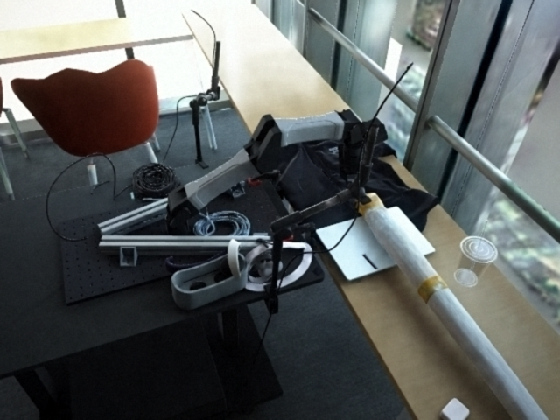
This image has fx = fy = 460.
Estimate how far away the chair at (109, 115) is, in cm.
220.3
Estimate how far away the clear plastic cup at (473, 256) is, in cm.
127.2
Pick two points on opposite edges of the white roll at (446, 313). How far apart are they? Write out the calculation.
True size ~ 6.6 cm
Endpoints: (439, 320), (460, 304)
Size in the image = sqrt((460 - 439)**2 + (320 - 304)**2) = 26 px
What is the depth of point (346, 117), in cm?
123.1
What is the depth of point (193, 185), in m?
1.23
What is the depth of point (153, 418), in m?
1.48
